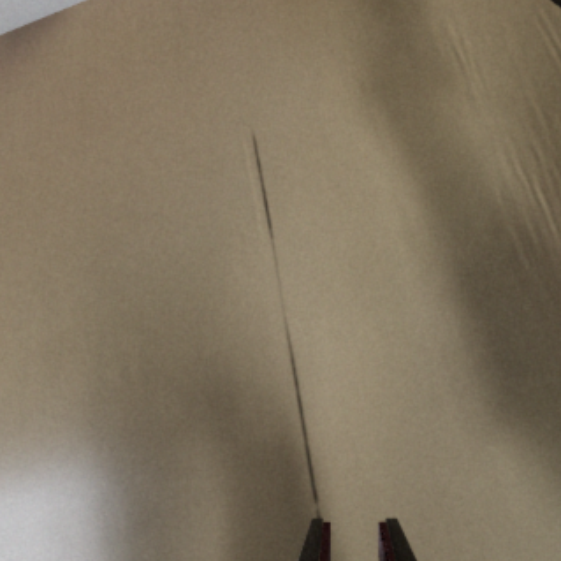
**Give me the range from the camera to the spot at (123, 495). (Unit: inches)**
14.9 in

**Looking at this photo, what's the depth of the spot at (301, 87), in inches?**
18.6 in

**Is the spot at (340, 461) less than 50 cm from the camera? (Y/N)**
Y

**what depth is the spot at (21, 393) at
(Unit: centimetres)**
45.0 cm

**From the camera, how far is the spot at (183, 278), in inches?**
17.1 in

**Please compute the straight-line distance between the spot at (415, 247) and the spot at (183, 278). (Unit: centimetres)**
20.3 cm

